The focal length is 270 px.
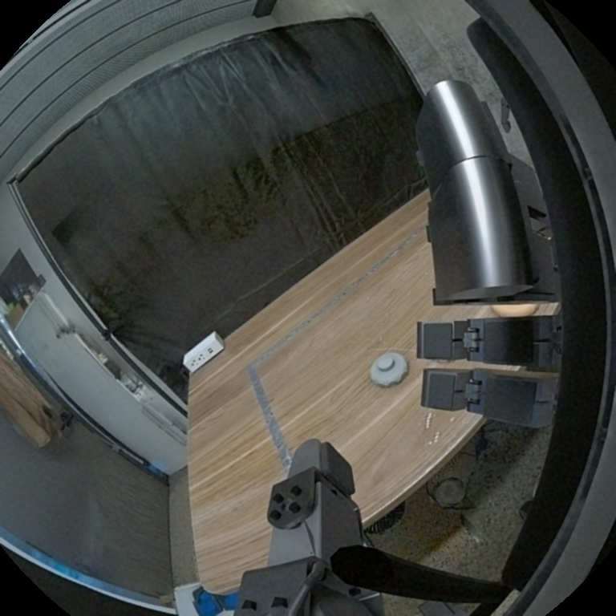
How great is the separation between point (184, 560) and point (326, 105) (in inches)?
93.66

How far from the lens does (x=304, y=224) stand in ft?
2.819

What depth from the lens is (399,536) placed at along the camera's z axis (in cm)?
74.3

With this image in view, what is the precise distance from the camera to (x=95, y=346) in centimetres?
127.4

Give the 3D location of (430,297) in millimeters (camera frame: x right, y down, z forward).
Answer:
(236, -21, 480)

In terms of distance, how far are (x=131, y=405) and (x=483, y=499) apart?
2.010 m

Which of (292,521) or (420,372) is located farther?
(420,372)

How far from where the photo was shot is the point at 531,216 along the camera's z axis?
6.5 centimetres

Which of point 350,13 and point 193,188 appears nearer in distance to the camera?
point 193,188

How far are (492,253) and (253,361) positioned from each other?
0.653 metres

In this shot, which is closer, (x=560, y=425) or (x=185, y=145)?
(x=560, y=425)

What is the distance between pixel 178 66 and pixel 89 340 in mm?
1520

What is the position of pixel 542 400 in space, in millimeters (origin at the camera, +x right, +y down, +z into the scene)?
(110, 44, 86)

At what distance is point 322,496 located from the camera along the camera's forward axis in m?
0.077

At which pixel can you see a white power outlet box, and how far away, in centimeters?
(194, 354), 77.5 centimeters

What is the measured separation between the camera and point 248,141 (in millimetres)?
698

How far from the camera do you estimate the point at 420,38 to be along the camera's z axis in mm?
651

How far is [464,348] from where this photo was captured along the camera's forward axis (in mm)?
137
